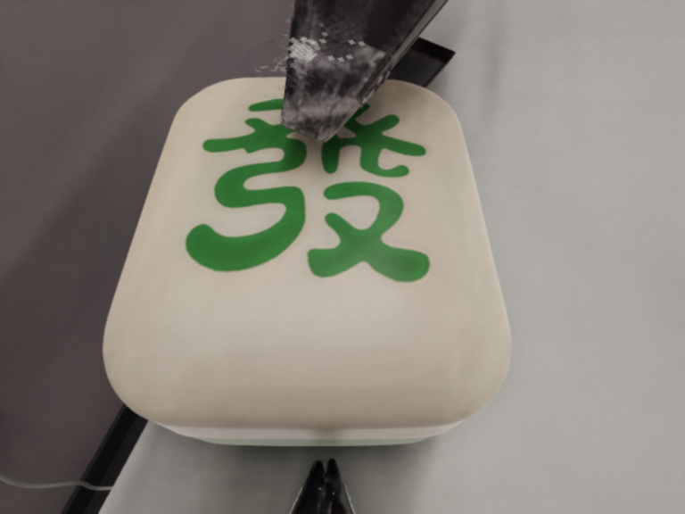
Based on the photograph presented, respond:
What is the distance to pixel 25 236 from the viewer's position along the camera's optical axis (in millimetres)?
425

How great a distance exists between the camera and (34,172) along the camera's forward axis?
0.41m

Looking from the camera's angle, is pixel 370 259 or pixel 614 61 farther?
pixel 614 61

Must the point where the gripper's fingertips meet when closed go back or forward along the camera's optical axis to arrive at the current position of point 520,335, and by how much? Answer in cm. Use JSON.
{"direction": "forward", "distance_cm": 3.7}

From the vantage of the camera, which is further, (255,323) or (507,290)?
(507,290)

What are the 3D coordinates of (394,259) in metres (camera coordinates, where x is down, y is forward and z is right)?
(0.000, 0.076, 0.010)

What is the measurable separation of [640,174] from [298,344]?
0.19 metres

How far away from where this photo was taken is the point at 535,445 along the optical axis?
0.382ft

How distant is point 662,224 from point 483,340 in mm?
142

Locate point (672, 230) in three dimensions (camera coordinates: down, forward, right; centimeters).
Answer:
(-1.1, 16.0, 13.7)

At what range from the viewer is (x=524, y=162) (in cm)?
17.8

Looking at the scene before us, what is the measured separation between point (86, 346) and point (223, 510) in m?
0.57

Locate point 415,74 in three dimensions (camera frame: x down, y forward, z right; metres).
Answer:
(-0.079, 0.167, 0.031)

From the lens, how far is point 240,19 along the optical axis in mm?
726

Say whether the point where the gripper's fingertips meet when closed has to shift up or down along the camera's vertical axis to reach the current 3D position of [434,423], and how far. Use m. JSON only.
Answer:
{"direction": "up", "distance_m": 0.023}

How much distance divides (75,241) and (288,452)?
50.5 centimetres

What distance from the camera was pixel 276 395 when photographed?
7.0 cm

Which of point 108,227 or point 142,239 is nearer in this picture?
point 142,239

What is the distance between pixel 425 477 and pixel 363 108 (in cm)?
10.4

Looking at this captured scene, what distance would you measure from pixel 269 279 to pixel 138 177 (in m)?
0.59

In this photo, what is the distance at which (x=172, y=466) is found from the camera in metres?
0.11

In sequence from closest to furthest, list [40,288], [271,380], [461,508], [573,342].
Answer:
[271,380] < [461,508] < [573,342] < [40,288]

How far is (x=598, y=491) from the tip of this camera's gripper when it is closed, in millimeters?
80

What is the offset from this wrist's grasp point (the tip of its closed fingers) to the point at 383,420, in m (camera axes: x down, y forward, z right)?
(-0.024, -0.025, 0.012)

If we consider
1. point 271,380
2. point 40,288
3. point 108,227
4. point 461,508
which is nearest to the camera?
point 271,380

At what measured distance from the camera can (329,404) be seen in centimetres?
7.0

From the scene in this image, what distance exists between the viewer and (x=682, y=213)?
16.5 centimetres
